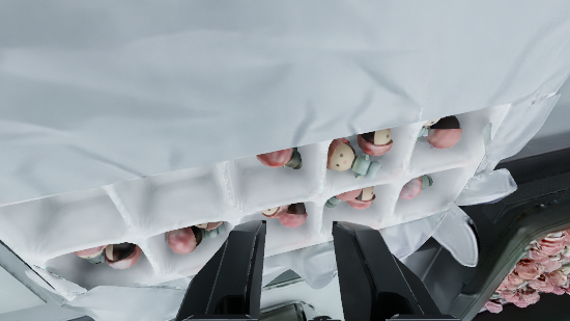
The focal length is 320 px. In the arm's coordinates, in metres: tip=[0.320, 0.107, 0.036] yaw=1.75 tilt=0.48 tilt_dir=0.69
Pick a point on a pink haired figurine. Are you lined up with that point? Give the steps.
Pink haired figurine: pixel (343, 162)
Where the gripper would land: (270, 151)
Offset right in the image ~ 0.039 m
Offset up in the image ~ -0.015 m
Image right, in the arm's axes = (cos(yaw), sin(yaw)) = (cos(1.75), sin(1.75)) = (-0.178, 0.984)
Image up, in the arm's axes = (-sin(yaw), cos(yaw)) = (-0.984, -0.178)
Move = offset right * image right + offset up * image up = 0.039 * (-0.178, 0.984) + (-0.015) * (-0.984, -0.178) = (0.008, 0.041) m
Goal = tip + move = (0.320, 0.107) + (0.008, 0.041) = (0.328, 0.148) m
Length of the move = sqrt(0.008**2 + 0.041**2) = 0.042 m
Lined up (within 0.02 m)? 0.042 >= 0.02, so no
